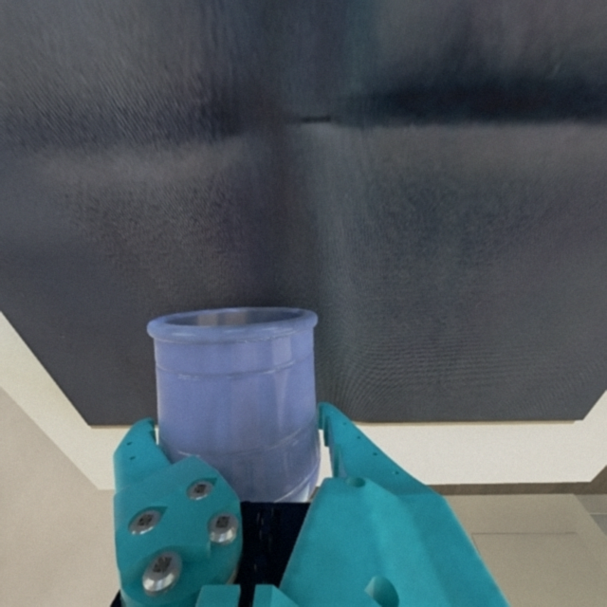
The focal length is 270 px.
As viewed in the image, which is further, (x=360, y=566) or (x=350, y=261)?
(x=350, y=261)

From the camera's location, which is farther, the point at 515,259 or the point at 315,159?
the point at 515,259

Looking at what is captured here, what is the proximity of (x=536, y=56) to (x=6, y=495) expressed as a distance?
39.2 centimetres

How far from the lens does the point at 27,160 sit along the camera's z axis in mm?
119

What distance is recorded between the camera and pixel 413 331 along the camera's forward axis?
16.4 cm

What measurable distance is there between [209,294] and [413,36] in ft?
0.467

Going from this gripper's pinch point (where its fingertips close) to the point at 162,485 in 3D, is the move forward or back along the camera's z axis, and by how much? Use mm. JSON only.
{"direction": "back", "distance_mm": 75}

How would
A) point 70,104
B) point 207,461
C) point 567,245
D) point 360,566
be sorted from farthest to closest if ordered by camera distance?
point 567,245 > point 70,104 > point 207,461 > point 360,566

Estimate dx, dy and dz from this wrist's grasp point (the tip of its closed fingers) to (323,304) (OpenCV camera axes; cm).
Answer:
(2.1, -5.0, 2.3)

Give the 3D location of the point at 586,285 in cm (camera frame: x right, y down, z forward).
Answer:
(15.5, -1.0, 14.6)

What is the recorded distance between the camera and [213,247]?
0.138 metres

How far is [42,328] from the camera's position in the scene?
166 millimetres

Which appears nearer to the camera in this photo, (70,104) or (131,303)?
(70,104)

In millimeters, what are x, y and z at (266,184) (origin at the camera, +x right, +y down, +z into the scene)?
(-17, -55, 122)

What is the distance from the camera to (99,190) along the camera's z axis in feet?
0.408

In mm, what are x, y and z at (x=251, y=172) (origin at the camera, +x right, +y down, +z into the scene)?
(-23, -59, 120)

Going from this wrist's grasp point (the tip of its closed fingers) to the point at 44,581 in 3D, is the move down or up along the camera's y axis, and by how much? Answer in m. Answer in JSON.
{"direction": "down", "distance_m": 0.174}

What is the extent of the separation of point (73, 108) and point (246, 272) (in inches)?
3.77

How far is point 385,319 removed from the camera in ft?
0.522

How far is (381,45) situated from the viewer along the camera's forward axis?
3.85 inches

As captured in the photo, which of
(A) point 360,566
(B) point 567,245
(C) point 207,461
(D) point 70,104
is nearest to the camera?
(A) point 360,566

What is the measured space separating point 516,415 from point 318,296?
185 millimetres

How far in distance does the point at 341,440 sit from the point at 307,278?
82mm

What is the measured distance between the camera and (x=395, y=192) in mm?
123

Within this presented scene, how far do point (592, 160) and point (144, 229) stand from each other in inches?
8.16

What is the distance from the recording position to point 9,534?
194 mm

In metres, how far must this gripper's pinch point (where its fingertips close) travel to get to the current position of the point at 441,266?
0.109
